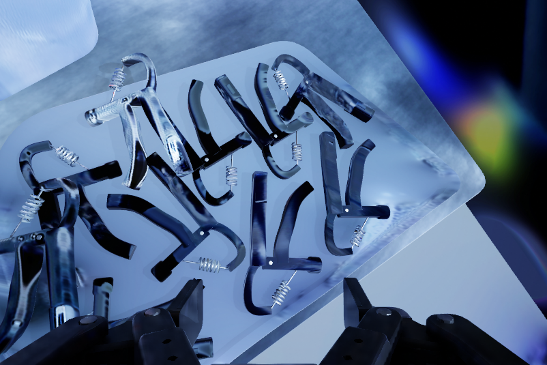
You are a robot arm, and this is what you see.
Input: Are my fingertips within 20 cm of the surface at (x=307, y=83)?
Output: nope
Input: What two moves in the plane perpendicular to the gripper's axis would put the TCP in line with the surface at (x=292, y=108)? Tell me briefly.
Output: Go 1.3 cm right and 12.8 cm up.
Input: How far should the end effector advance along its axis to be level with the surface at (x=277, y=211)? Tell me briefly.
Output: 25.5 cm in the pointing direction.
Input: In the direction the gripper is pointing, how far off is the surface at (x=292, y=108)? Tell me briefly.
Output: 28.2 cm ahead.
